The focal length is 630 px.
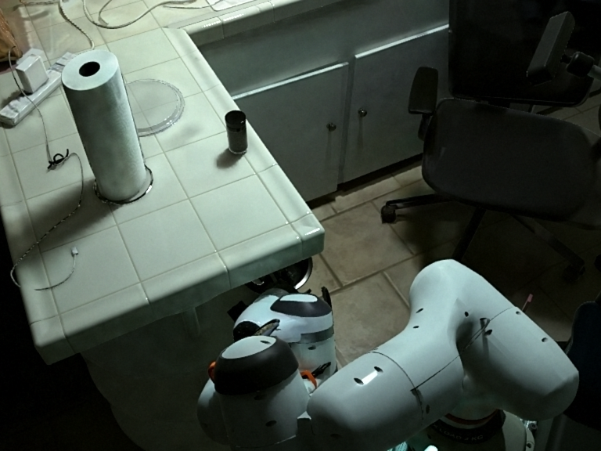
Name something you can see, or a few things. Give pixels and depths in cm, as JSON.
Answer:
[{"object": "white power adapter", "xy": [37, 73], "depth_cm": 144.4}, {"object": "white paper towel roll", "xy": [103, 140], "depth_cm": 113.9}, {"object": "dark spice jar", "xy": [242, 142], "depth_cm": 132.7}, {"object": "charging cable", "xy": [58, 162], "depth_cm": 132.8}]

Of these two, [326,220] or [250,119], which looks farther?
[326,220]

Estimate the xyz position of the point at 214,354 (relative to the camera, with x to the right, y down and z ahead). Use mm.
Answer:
(-194, 289, 1396)

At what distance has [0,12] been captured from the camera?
1.65 meters

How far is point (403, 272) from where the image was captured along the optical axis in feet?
7.48

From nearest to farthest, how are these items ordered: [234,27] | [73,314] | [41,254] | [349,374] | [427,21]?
[349,374] → [73,314] → [41,254] → [234,27] → [427,21]

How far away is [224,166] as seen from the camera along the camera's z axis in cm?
132.9

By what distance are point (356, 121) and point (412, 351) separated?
5.088ft

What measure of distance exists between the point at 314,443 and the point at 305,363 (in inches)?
15.67

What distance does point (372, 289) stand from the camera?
2.23m

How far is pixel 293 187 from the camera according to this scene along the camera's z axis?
128.4cm

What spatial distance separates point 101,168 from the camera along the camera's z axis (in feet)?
3.91

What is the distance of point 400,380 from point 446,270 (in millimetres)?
219

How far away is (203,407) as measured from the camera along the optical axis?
32.37 inches

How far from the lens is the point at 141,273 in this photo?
3.783ft

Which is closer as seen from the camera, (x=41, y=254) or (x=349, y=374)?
(x=349, y=374)

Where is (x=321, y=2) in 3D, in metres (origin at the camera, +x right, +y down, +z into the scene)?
(0.058, -0.634, 1.788)

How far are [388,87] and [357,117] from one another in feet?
0.47
